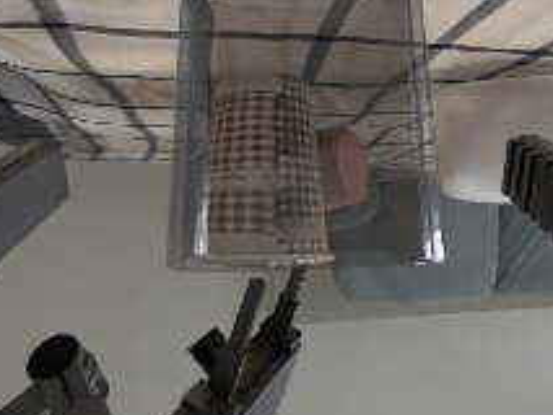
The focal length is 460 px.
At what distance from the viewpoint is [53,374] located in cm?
62.1

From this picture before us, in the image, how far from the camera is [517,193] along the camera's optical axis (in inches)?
3.52

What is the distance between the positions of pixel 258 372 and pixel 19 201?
1.215ft

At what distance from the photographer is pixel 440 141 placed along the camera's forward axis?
22.3 cm

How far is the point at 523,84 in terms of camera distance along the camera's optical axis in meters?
0.213

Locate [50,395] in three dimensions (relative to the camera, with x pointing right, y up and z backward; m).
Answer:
(-0.255, -0.206, -0.604)

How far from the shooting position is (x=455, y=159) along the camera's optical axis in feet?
0.718

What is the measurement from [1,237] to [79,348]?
2.029 ft

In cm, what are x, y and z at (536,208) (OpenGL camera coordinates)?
(4.8, 0.1, -8.2)

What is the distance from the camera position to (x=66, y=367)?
0.626 metres

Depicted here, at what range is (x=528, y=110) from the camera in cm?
20.4

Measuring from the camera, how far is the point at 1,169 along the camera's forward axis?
8.2cm

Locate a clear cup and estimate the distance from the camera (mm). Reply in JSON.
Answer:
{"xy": [292, 110], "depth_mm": 92}
